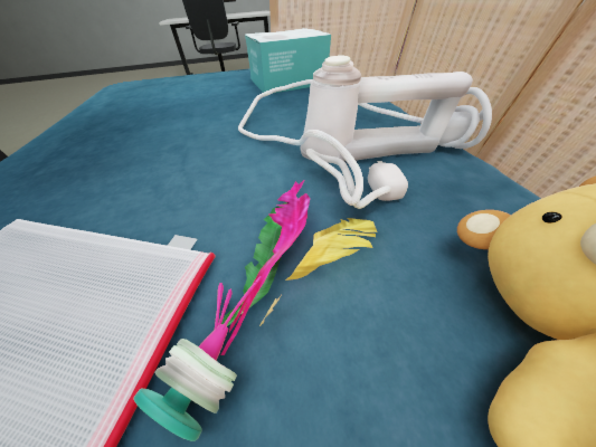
[request] Can you tell if the white handheld steamer seen at (329, 113) is more than 0.6m away from the camera?
A: No
B: Yes
[reply] A: No
[request] Looking at this photo, what's the depth of the colourful feather shuttlecock seen at (180, 370)?
A: 0.21m
B: 0.14m
C: 0.10m
D: 0.31m
[reply] C: 0.10m
[request] How far from the camera would you say the spot at pixel (554, 414) is?
A: 0.39m
B: 0.05m
C: 0.09m
D: 0.19m
[reply] C: 0.09m
[request] what depth is the spot at pixel (493, 265) at
A: 0.15m
B: 0.25m
C: 0.72m
D: 0.42m
[reply] A: 0.15m
[request] Which is closer: the spot at pixel (97, 316), the spot at pixel (530, 403)?
A: the spot at pixel (97, 316)
B: the spot at pixel (530, 403)
[reply] B: the spot at pixel (530, 403)
